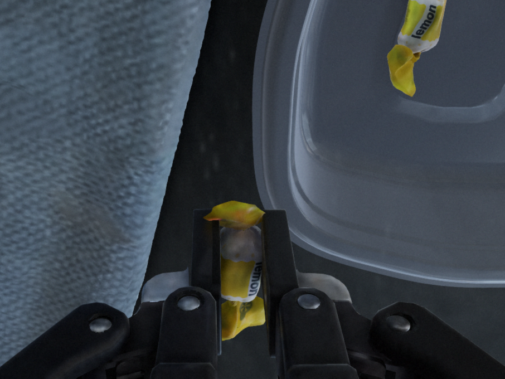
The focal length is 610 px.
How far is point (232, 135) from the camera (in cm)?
27.7
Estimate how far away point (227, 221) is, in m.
0.167
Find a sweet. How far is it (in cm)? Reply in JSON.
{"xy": [411, 35], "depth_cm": 24.1}
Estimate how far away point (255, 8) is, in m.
0.251
